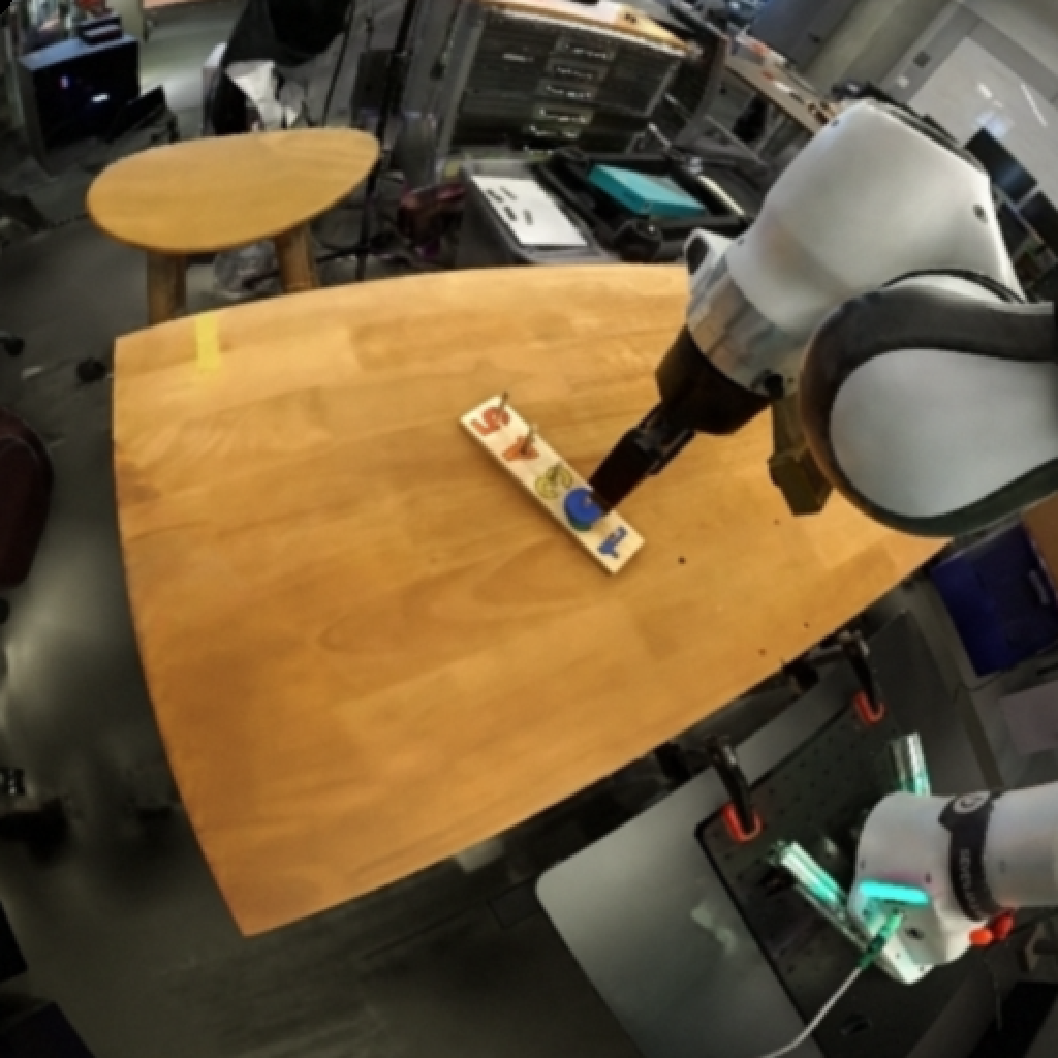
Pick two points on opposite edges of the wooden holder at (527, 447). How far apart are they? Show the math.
Real size ≈ 21.5 cm
Edges: (480, 405), (631, 555)
Size in pixels = √((631 - 480)² + (555 - 405)²) = 213 px
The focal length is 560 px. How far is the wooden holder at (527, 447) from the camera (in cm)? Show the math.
Distance = focal length · real size / size in pixels = 560 · 21.5 / 213 = 56.5 cm
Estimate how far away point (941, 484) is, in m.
0.165
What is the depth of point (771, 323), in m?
0.264
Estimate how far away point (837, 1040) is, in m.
0.392
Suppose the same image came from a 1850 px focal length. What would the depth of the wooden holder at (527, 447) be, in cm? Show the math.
Distance = focal length · real size / size in pixels = 1850 · 21.5 / 213 = 186.7 cm
